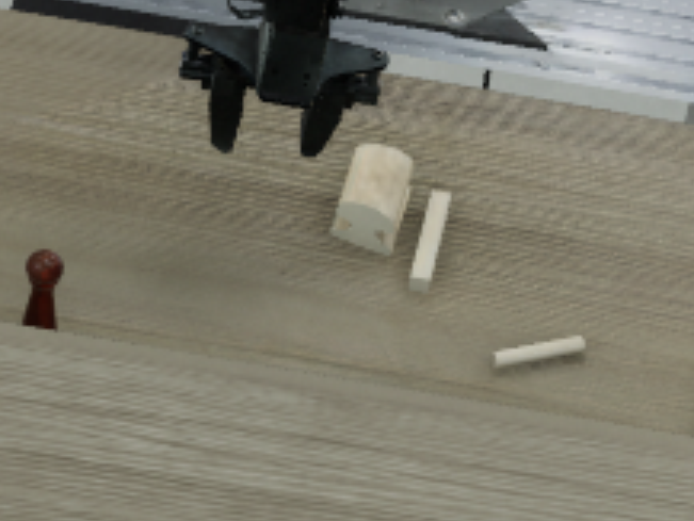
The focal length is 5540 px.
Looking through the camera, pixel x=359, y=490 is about 2.52 m away.
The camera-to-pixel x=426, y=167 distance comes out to 2.90 m.
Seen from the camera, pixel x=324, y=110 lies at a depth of 2.73 m.
